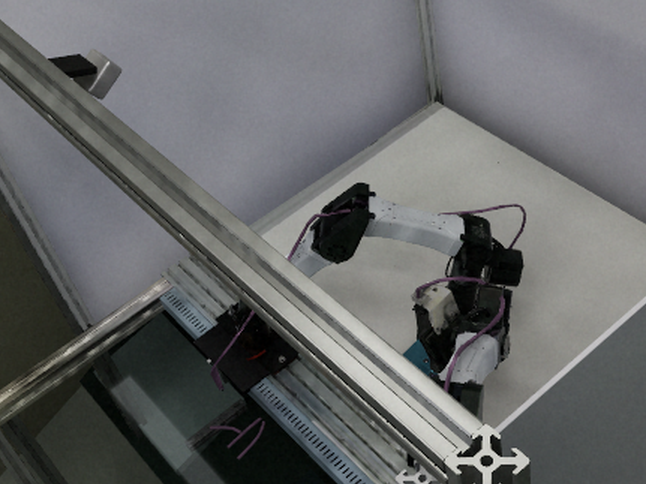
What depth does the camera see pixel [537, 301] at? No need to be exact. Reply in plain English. That's 2.0 meters.
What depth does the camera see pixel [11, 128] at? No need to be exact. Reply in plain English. That's 1.8 meters.
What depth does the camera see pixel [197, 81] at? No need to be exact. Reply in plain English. That's 2.0 meters.
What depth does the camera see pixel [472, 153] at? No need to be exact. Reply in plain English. That's 2.3 meters.
